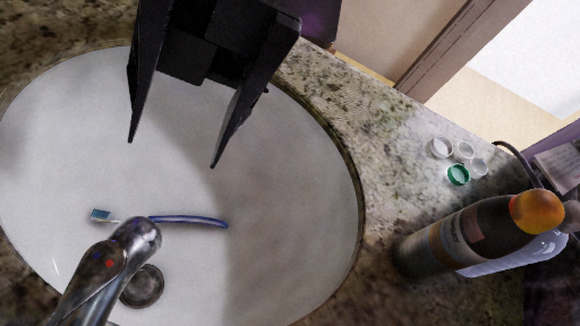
What's the range from the camera to the sun spray at <458, 249>?
(A) 34.5 centimetres
(B) 21.8 centimetres
(C) 8.7 centimetres
(D) 13.7 centimetres
-> (A) 34.5 centimetres
What's the range from the camera to the dark blue toothbrush at <194, 219>?
(A) 85.8 centimetres
(B) 51.8 centimetres
-> (B) 51.8 centimetres
What's the range from the camera to the spot at pixel <180, 5>?
(A) 20.1 centimetres
(B) 28.5 centimetres
-> (B) 28.5 centimetres
What's the range from the camera to the spot at pixel <188, 156>?
(A) 55.0 centimetres
(B) 25.6 centimetres
-> (A) 55.0 centimetres
What's the range from the camera to the spot at pixel <462, 246>?
(A) 9.0 centimetres
(B) 17.4 centimetres
(C) 65.8 centimetres
(D) 33.9 centimetres
-> (D) 33.9 centimetres
What's the range from the camera to the spot at pixel <305, 212>?
(A) 54.1 centimetres
(B) 29.9 centimetres
-> (A) 54.1 centimetres
Compute the depth of the spot at pixel <525, 214> in camera coordinates.
(A) 123.3 centimetres
(B) 46.6 centimetres
(C) 75.8 centimetres
(D) 28.7 centimetres
-> (D) 28.7 centimetres
